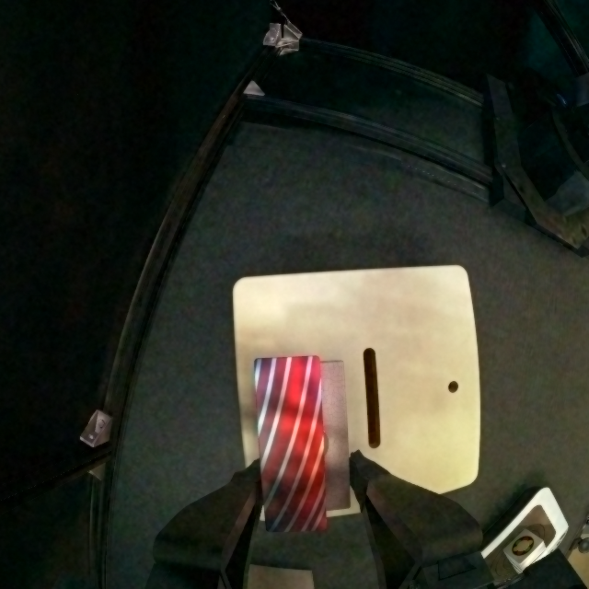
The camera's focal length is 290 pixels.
<question>Find the distance between the spot at (385,397) and the camera. Tell me briefly.</question>
<answer>Maybe 0.154 metres.</answer>
<question>Find the distance between the spot at (570,251) and the camera. Tell me briefly.</question>
<answer>Maybe 0.290 metres.</answer>
<question>Find the distance between the spot at (444,302) and the camera. Tell me briefly.</question>
<answer>Maybe 0.164 metres.</answer>
<question>Find the distance between the spot at (437,127) and the camera. Tell me briefly.</question>
<answer>Maybe 0.322 metres.</answer>
<question>Find the distance between the spot at (539,444) and the camera. Tell me briefly.</question>
<answer>Maybe 0.241 metres.</answer>
